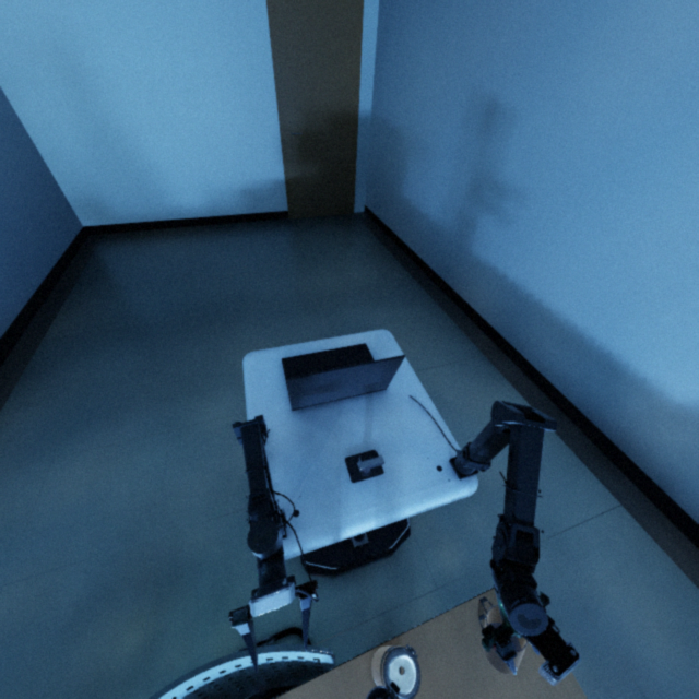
- how far away is the laptop near (315, 369) from the black bottle lid near (400, 686)
Give it in meters. Leave out the unit.
= 0.89
- How far is the black bottle lid near (400, 686) from where the picture was taken (meters)? Leave out the unit.
= 0.48
- Camera distance of the point at (646, 198) (meters)? Leave out the unit.
= 1.40
- How far does the laptop near (315, 369) lie from the point of view of this shot (meters)? Leave out the unit.
= 1.20
- Which would the camera see as farther away: the point at (552, 343) or the point at (395, 482)?
= point at (552, 343)
- How far do you reckon the point at (552, 343) is from the point at (395, 482) (meters)? Leave out the unit.
= 1.72
- So how far away from us is the point at (411, 465) in this picture (meters)? Leave out the unit.
= 0.96
